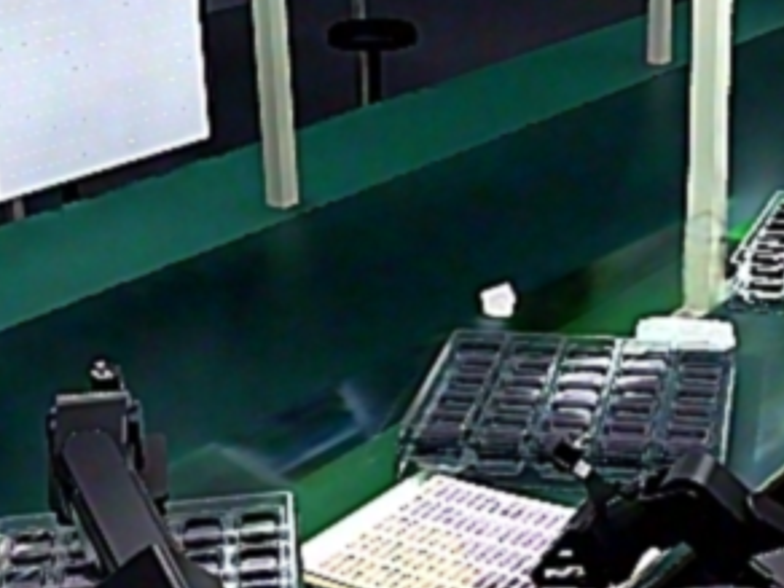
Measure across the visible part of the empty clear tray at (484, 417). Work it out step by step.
True span ~ 37.6 cm
Edge pixels: (421, 388), (730, 405)
Apparent span = sqrt((730 - 421)**2 + (405 - 388)**2) = 309 px
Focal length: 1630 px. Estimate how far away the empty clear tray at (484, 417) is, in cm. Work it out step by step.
Distance = focal length * true span / apparent span = 1630 * 37.6 / 309 = 198.3 cm
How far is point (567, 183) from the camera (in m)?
2.965
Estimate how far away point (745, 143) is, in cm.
320.9
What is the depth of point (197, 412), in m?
2.071
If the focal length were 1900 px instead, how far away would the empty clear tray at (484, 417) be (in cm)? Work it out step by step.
Distance = focal length * true span / apparent span = 1900 * 37.6 / 309 = 231.2 cm
